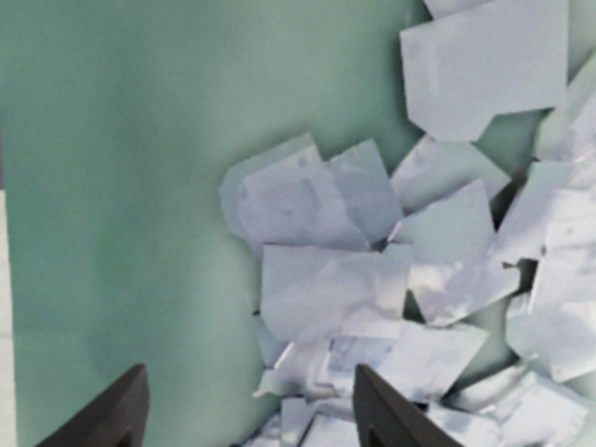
Tell me the distance between pixel (x=229, y=256) and the grey plate located at (x=465, y=97). Use m.
0.092 m
Tell me the distance between pixel (x=71, y=356) and pixel (x=257, y=134). Use m.
0.115 m
Tell me the distance between pixel (x=377, y=53) and pixel (x=556, y=440). Use m.
0.181 m
Tell me the distance between pixel (x=102, y=324) and pixel (x=542, y=30). Use m.
0.176 m
Which of the grey plate located at (x=465, y=97) and pixel (x=556, y=440) is at the front, depth-wise?
The grey plate located at (x=465, y=97)
What depth does the camera see pixel (x=542, y=30) at, in m?
0.114 m
